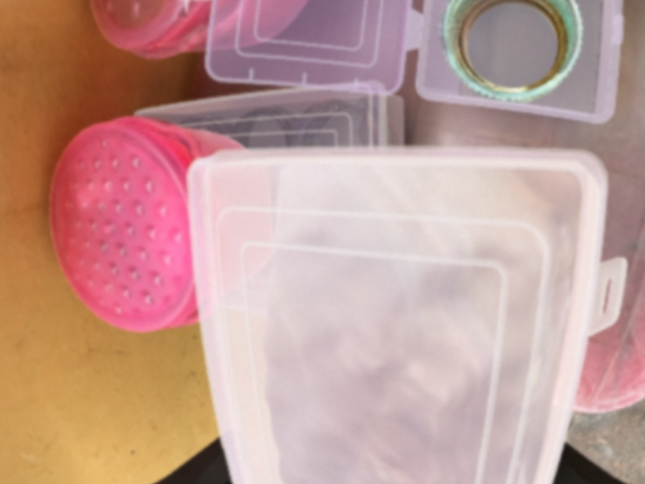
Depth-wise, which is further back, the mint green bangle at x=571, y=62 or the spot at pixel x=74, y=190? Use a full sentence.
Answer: Between the mint green bangle at x=571, y=62 and the spot at pixel x=74, y=190, the object deeper in the scene is the spot at pixel x=74, y=190.
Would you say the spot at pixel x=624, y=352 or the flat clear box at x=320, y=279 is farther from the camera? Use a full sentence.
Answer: Of the pair the spot at pixel x=624, y=352 and the flat clear box at x=320, y=279, the one farther out is the spot at pixel x=624, y=352.
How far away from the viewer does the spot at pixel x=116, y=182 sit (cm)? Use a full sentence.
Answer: The distance from the camera to the spot at pixel x=116, y=182 comes out to 23.5 cm.
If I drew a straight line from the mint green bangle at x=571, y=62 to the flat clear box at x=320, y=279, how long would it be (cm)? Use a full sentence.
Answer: Between the mint green bangle at x=571, y=62 and the flat clear box at x=320, y=279, the distance is 16.1 cm.
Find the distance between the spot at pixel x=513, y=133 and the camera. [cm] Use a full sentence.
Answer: In camera coordinates, the spot at pixel x=513, y=133 has a depth of 24.9 cm.
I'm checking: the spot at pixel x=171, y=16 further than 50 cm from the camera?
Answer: no
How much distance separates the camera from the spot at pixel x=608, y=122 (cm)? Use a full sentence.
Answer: The depth of the spot at pixel x=608, y=122 is 21.7 cm.
